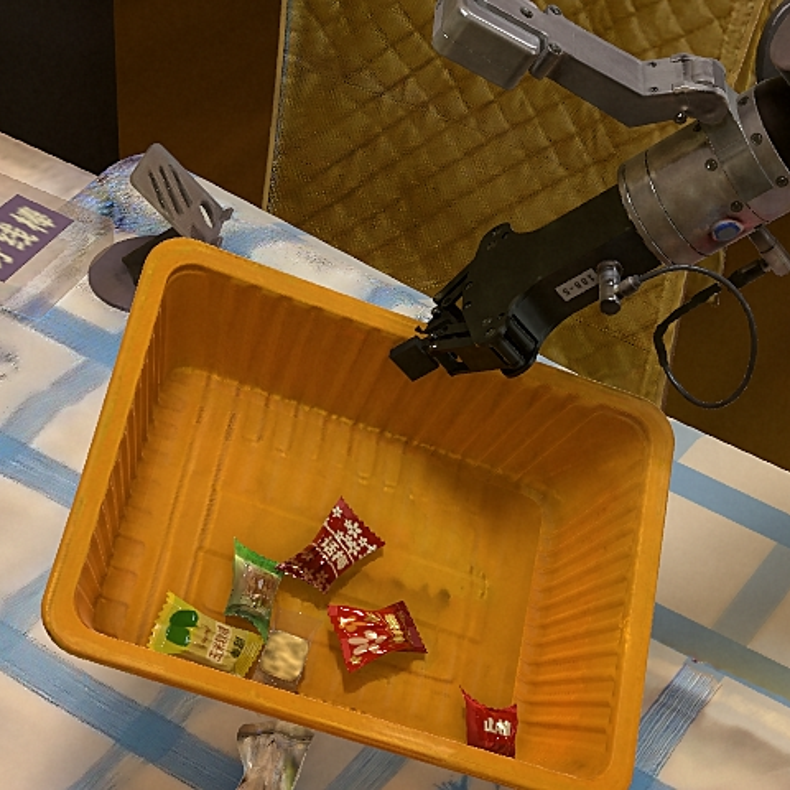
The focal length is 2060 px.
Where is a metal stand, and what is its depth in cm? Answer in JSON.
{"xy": [104, 282], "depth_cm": 139.6}
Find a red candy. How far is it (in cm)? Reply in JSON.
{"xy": [364, 639], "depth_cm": 96.7}
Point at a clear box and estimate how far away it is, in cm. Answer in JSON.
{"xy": [13, 252], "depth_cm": 138.2}
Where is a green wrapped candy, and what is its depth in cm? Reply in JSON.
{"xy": [247, 594], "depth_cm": 95.2}
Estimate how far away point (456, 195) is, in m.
1.84
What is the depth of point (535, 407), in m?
1.02
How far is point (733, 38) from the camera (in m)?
1.63
